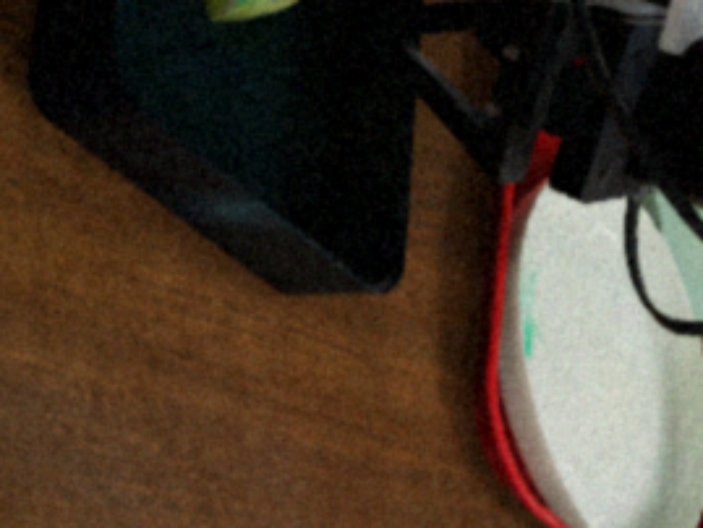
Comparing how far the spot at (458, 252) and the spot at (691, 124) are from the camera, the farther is the spot at (458, 252).
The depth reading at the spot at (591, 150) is 34 in.
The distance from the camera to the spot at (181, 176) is 35 in.
